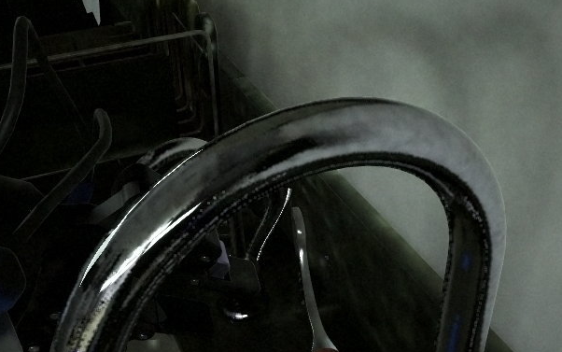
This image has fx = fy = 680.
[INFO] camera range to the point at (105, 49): 529mm.
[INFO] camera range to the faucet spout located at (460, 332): 236mm.
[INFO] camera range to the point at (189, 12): 596mm.
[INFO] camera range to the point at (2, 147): 250mm.
